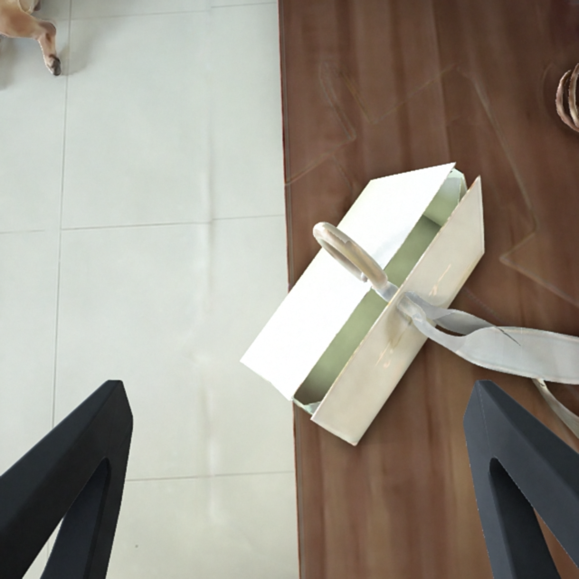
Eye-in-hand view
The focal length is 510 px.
Give me the difference in range between the spot at column 196, row 341 and the spot at column 519, row 557, the first being farther. [mm] 1089
Which one is more in the foreground, the cream gift box @ column 338, row 343 or the spot at column 4, row 14? cream gift box @ column 338, row 343
i need the depth for the spot at column 461, row 146
[mm] 299
camera to the spot at column 211, row 372 distance pls
[mm] 1163
